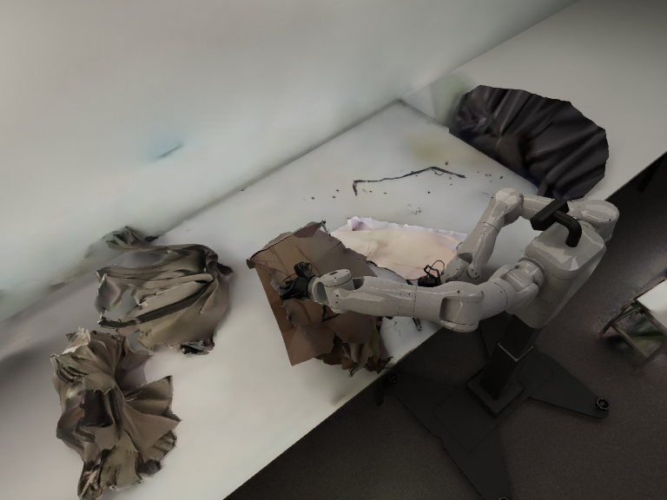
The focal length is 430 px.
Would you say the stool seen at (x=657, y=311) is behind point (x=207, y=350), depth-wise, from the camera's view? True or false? True
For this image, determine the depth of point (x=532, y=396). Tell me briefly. Close to 2.26 m.
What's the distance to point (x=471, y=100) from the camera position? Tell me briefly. Maybe 2.28 m.
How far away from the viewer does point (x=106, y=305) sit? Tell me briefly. Maybe 1.60 m.
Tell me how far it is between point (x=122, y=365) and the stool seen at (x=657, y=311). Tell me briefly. My estimate is 2.43 m.
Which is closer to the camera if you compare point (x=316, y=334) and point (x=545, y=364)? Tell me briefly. Point (x=316, y=334), by the look of it.
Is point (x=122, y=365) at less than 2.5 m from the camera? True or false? True
